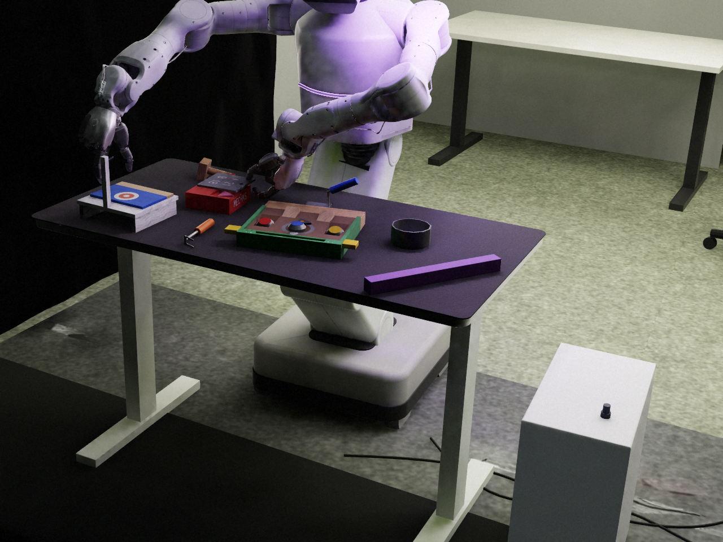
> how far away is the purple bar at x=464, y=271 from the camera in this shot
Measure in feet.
approximately 8.0 feet
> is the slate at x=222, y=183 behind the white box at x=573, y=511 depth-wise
yes
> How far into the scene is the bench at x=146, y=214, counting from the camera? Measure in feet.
approximately 8.7 feet
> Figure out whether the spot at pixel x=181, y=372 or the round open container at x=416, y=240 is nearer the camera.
the round open container at x=416, y=240
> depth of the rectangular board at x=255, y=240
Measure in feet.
approximately 8.4 feet
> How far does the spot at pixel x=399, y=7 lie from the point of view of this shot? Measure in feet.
approximately 9.2 feet
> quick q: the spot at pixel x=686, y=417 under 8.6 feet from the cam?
no
